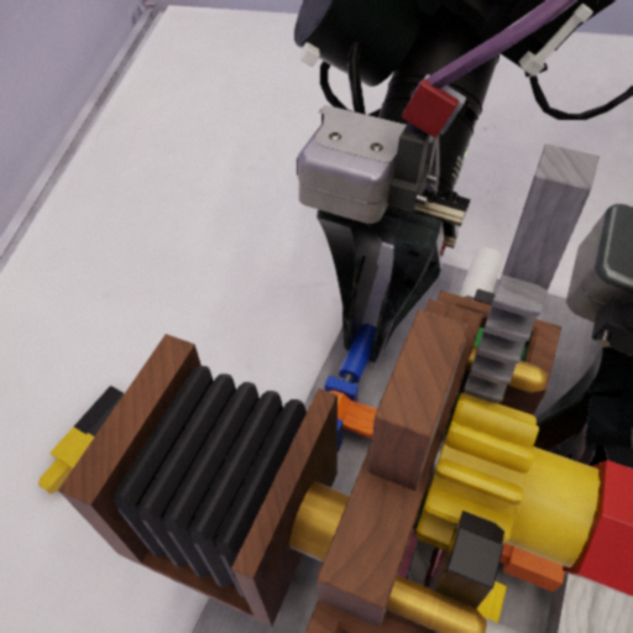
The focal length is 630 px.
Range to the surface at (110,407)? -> Approximately 16.2 inches
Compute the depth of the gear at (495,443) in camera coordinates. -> Approximately 5.8 inches
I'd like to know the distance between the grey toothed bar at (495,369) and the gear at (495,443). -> Approximately 0.7 inches
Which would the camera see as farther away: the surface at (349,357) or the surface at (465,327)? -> The surface at (349,357)
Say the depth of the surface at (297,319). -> Approximately 18.6 inches
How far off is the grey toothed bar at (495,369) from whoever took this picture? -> Approximately 6.1 inches
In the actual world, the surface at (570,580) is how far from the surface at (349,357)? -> Approximately 7.0 inches
